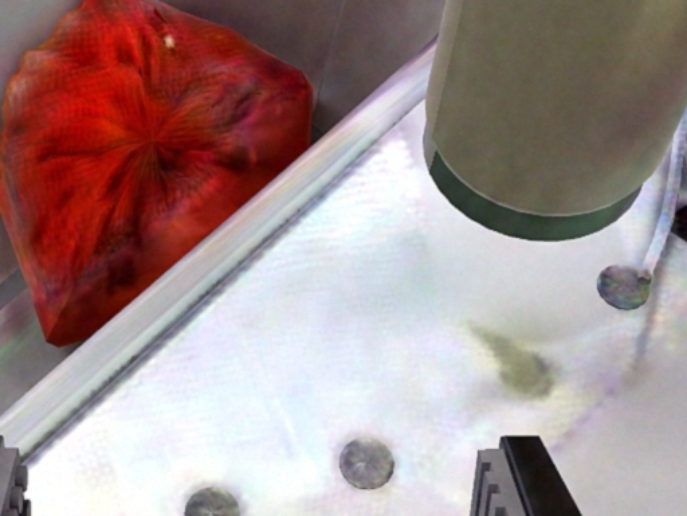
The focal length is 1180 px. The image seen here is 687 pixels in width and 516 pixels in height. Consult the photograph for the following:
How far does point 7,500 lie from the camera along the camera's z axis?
133 millimetres

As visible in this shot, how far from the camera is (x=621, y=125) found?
0.17 metres

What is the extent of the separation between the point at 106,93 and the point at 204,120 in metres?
0.07

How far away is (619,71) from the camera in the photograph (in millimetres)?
160

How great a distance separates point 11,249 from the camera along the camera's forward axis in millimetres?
882

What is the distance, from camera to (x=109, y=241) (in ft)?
2.67

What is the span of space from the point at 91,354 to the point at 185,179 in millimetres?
270

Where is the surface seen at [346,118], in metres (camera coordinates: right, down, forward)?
(0.001, -0.076, 0.649)

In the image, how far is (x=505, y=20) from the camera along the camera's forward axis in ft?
0.53

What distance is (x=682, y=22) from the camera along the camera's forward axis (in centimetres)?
15.4

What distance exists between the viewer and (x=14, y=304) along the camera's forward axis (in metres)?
0.89

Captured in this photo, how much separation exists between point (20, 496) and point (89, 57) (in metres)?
0.74

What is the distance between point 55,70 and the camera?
0.81 meters

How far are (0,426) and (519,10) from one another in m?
0.44

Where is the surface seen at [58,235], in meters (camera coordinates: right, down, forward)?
(-0.201, -0.016, 0.820)

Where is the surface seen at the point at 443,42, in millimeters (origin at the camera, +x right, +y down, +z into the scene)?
(15, -32, 179)
